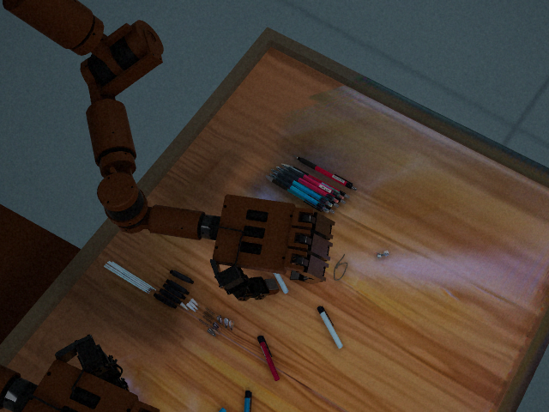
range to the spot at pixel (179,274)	1.39 m.
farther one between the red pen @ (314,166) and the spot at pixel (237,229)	The red pen @ (314,166).
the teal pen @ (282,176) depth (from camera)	1.48 m.
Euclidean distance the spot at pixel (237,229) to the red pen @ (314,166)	0.30 m.
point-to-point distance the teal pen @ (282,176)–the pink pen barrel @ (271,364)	0.38 m.
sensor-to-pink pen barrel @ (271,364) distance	1.31 m.
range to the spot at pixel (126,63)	1.37 m.
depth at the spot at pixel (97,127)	1.33 m.
